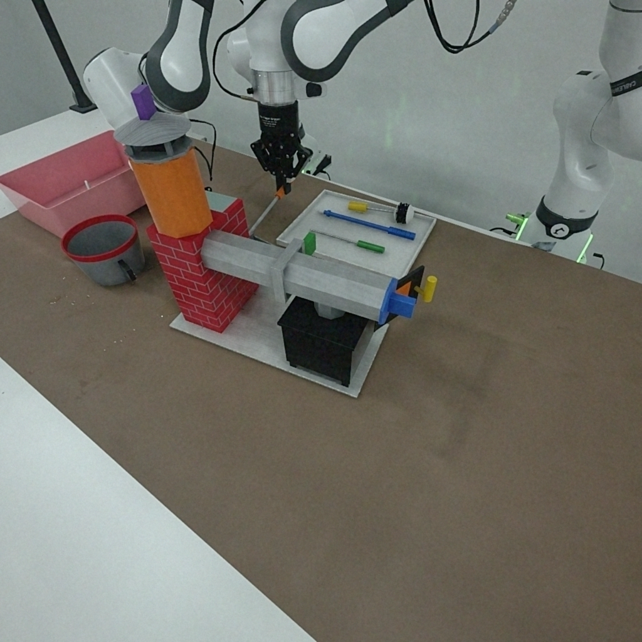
the bucket seen at (108, 254) camera range = 0.709 m
the brush seen at (406, 213) distance from viewpoint = 0.862 m
farther from viewpoint the lid seen at (165, 138) vs the long blue rod seen at (409, 236) = the long blue rod
the toy furnace seen at (232, 299)/point (350, 624) closer to camera = point (350, 624)
distance camera to the plug seen at (392, 299) = 0.488 m
distance from camera to point (497, 181) = 1.335 m
